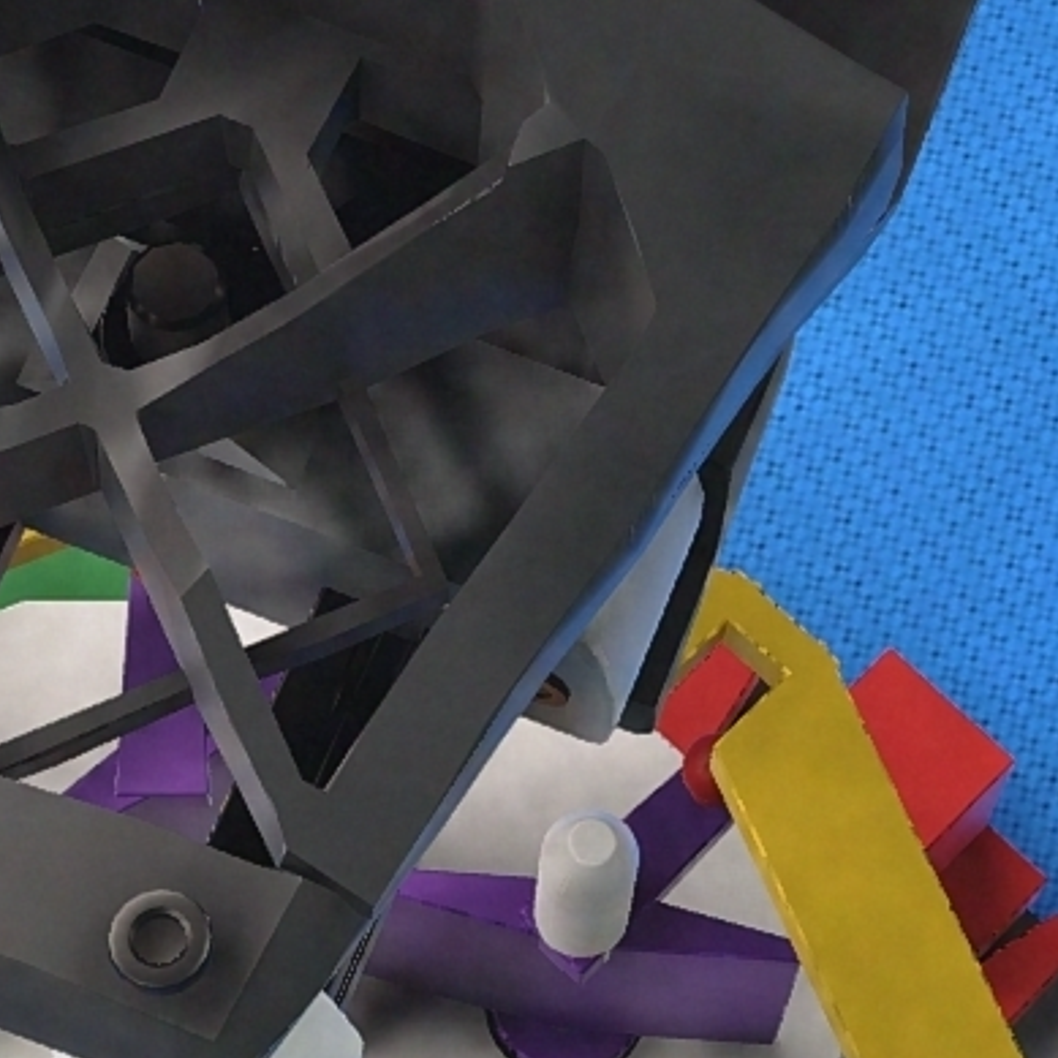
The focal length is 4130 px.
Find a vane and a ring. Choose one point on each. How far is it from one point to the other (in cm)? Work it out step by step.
Vane: pixel (548, 975), depth ≈ 36.1 cm
Ring: pixel (928, 1007), depth ≈ 33.0 cm
Gap across the image ≈ 3.2 cm
Depth gap = 36.1 - 33.0 = 3.1 cm
Straight-line distance = √(gap across the image² + depth gap²) = √(3.2² + 3.1²) = 4.5 cm
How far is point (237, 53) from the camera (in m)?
0.227
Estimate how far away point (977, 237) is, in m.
0.494
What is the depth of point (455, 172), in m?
0.239
